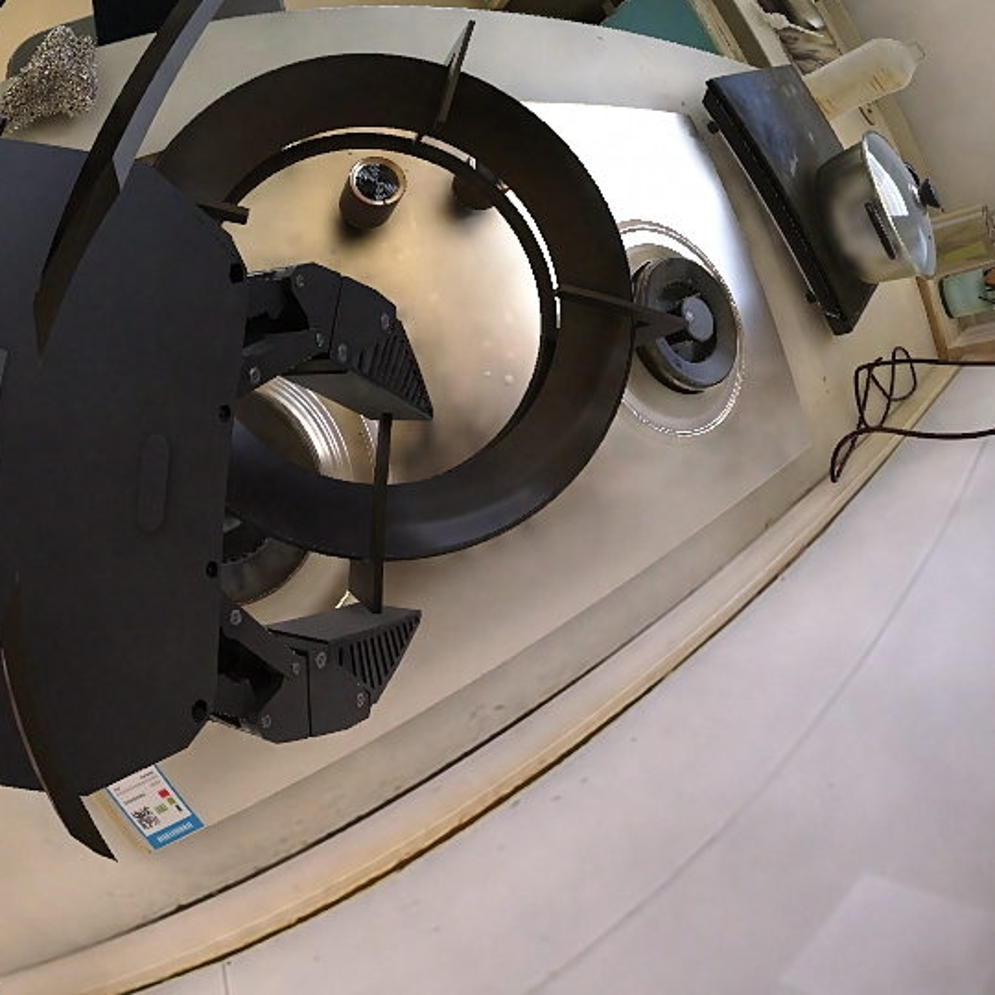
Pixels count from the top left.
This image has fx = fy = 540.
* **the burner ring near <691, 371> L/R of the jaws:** Right
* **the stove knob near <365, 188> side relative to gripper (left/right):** Left
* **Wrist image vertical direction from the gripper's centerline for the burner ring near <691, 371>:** Up
